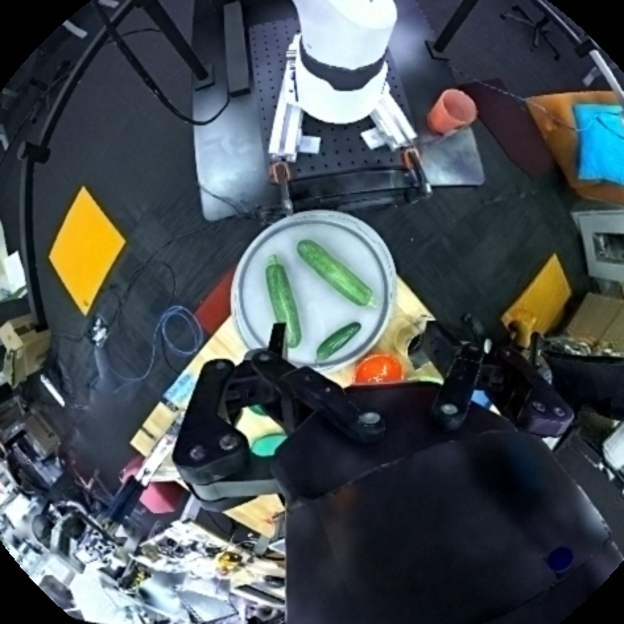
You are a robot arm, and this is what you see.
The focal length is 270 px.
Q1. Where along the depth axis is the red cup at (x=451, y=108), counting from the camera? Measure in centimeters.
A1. 39.1 cm or so.

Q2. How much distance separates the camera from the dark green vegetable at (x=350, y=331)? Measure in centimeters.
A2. Around 53.5 cm.

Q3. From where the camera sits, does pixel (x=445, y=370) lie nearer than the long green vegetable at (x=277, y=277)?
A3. yes

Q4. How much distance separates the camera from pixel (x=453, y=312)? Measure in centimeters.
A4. Somewhere near 131.8 cm.

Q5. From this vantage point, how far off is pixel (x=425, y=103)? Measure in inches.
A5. That's 16.5 in.

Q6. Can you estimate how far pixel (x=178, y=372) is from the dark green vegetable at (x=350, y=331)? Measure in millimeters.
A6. I get 1273 mm.

